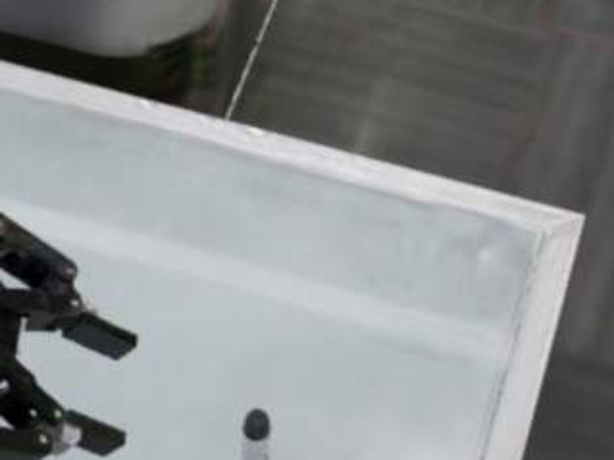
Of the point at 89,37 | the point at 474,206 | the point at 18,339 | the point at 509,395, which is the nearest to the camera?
the point at 18,339

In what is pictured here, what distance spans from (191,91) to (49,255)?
156.7 centimetres

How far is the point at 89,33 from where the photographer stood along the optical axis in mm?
2372

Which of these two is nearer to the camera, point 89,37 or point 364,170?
point 364,170

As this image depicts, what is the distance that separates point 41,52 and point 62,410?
156.0cm

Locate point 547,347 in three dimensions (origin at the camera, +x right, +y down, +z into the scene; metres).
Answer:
(0.174, 0.085, 1.263)

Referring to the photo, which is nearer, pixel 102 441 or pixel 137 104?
pixel 102 441

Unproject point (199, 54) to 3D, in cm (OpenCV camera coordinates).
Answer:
(-15.1, -24.6, 245.3)

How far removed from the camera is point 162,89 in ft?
8.04

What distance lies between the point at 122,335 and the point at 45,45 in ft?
4.89

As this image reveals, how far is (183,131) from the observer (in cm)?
136.4

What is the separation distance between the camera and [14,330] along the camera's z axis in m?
0.91

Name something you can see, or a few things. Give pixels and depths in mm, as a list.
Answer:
- marker (255,441): 968 mm

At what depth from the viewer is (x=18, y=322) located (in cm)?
91.4

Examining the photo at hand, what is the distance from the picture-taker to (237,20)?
2609mm

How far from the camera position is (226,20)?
2.53 meters

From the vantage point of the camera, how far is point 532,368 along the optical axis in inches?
49.29

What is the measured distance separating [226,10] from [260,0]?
24.7cm
